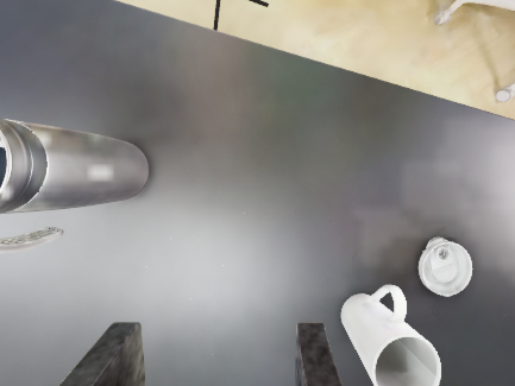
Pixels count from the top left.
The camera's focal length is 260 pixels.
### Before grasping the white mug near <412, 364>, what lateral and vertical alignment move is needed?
Right: 20.1 cm / down: 24.0 cm

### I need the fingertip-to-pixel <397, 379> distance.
39.0 cm

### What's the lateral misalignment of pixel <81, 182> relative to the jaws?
Left: 17.6 cm

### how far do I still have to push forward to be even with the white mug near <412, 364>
24.2 cm

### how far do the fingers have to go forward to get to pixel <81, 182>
19.0 cm

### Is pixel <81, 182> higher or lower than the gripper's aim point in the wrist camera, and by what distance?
Up: 1.4 cm

